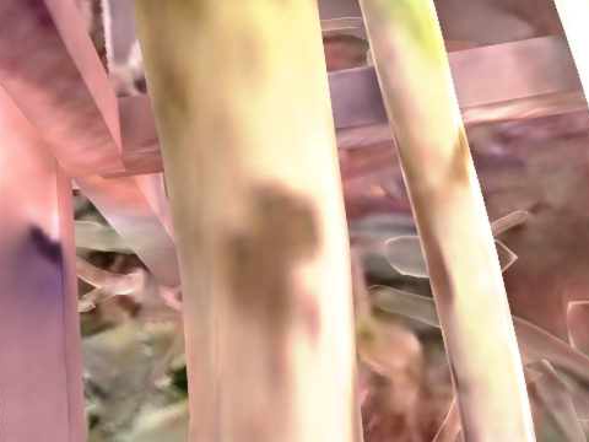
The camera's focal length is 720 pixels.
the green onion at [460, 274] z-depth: 8.0 inches
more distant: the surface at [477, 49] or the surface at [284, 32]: The surface at [477, 49]
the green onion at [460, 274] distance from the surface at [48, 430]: 5.0 inches
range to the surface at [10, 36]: 6.1 inches
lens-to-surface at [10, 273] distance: 8.6 inches
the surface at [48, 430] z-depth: 8.2 inches
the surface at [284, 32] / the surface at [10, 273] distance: 6.5 inches
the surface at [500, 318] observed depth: 8.0 inches
